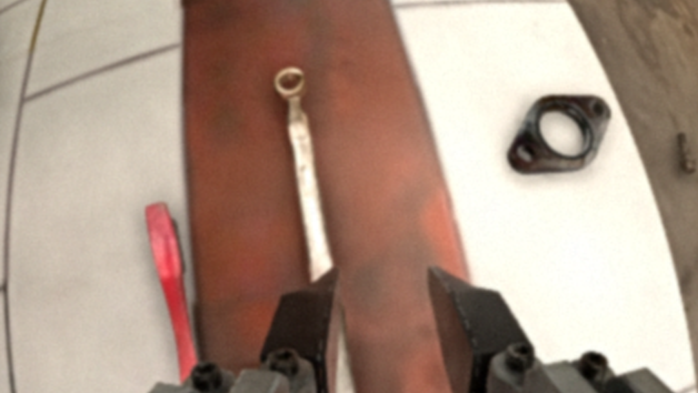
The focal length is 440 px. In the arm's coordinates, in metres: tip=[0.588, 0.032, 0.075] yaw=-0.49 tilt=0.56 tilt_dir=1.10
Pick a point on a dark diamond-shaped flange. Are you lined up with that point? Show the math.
Dark diamond-shaped flange: at (586, 104)
Where the gripper would land: (382, 285)
Error right in the image: about 0.098 m
Error up in the image: about 0.078 m
Image right, in the arm's axes = (cos(yaw), sin(yaw)) = (cos(-0.49), sin(-0.49)) = (0.882, -0.471)
Image up, in the arm's axes = (-sin(yaw), cos(yaw)) = (0.471, 0.882)
Move = error right * image right + error up * image up = 0.098 * (0.882, -0.471) + 0.078 * (0.471, 0.882) = (0.123, 0.023) m
Goal = tip + move = (0.588, 0.032) + (0.123, 0.023) = (0.711, 0.055) m
Length of the move = sqrt(0.123^2 + 0.023^2) = 0.125 m
Lined up (within 0.02 m)? 0.125 >= 0.02, so no
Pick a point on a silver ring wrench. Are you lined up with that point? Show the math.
Silver ring wrench: at (295, 115)
Where the gripper would land: (382, 285)
Error right in the image: about -0.032 m
Error up in the image: about 0.066 m
Image right, in the arm's axes = (cos(yaw), sin(yaw)) = (cos(-0.49), sin(-0.49)) = (0.882, -0.471)
Image up, in the arm's axes = (-sin(yaw), cos(yaw)) = (0.471, 0.882)
Move = error right * image right + error up * image up = -0.032 * (0.882, -0.471) + 0.066 * (0.471, 0.882) = (0.003, 0.073) m
Goal = tip + move = (0.588, 0.032) + (0.003, 0.073) = (0.591, 0.105) m
Length of the move = sqrt(0.003^2 + 0.073^2) = 0.073 m
Lined up (within 0.02 m)? 0.073 >= 0.02, so no
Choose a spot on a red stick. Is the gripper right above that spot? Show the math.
Red stick: at (157, 221)
Where the gripper would land: (382, 285)
Error right in the image: about -0.084 m
Error up in the image: about 0.023 m
Image right, in the arm's axes = (cos(yaw), sin(yaw)) = (cos(-0.49), sin(-0.49)) = (0.882, -0.471)
Image up, in the arm's axes = (-sin(yaw), cos(yaw)) = (0.471, 0.882)
Move = error right * image right + error up * image up = -0.084 * (0.882, -0.471) + 0.023 * (0.471, 0.882) = (-0.063, 0.060) m
Goal = tip + move = (0.588, 0.032) + (-0.063, 0.060) = (0.525, 0.092) m
Length of the move = sqrt((-0.063)^2 + 0.060^2) = 0.087 m
Lined up (within 0.02 m)? 0.087 >= 0.02, so no
